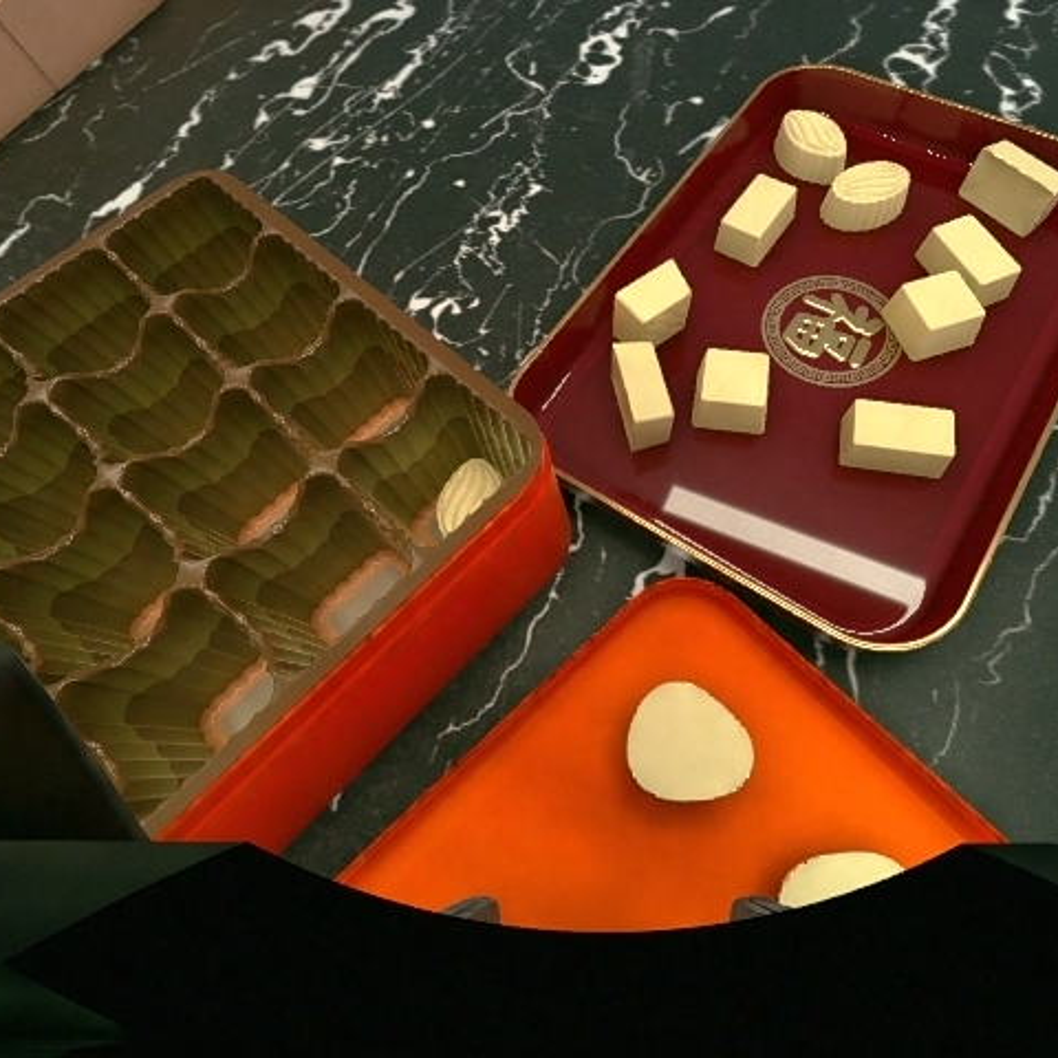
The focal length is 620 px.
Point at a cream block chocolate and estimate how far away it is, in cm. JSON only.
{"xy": [1028, 203], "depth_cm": 25.2}
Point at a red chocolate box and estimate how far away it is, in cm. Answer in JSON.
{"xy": [270, 783], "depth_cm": 15.5}
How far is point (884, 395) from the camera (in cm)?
23.4
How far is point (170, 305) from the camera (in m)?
0.194
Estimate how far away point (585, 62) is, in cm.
32.7
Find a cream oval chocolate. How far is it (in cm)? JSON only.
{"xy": [814, 142], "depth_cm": 26.8}
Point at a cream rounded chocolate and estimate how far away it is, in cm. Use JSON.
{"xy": [697, 757], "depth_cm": 17.6}
